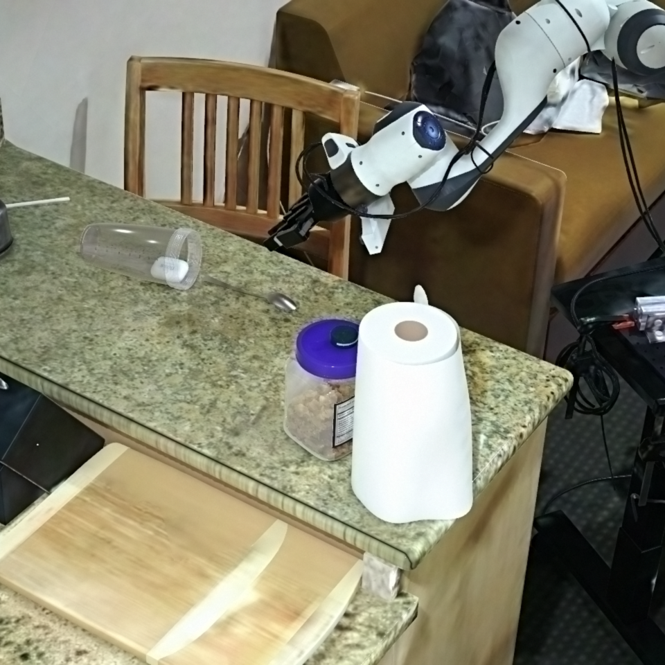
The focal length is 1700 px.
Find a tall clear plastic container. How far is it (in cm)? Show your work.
Position in the image: (118, 246)
Endpoints: (79, 250), (201, 260)
Apparent size = sqrt((201 - 79)^2 + (260 - 250)^2) = 122 px
True size ≈ 20.5 cm
Depth = focal length * true size / apparent size = 1700 * 20.5 / 122 = 285.7 cm
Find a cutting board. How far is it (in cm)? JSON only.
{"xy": [146, 577], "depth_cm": 245.4}
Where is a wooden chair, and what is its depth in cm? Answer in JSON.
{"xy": [185, 72], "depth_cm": 332.5}
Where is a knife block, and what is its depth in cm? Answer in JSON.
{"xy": [44, 443], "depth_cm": 253.0}
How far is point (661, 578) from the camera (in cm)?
366.7
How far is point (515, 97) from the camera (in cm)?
268.6
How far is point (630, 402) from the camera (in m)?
4.13
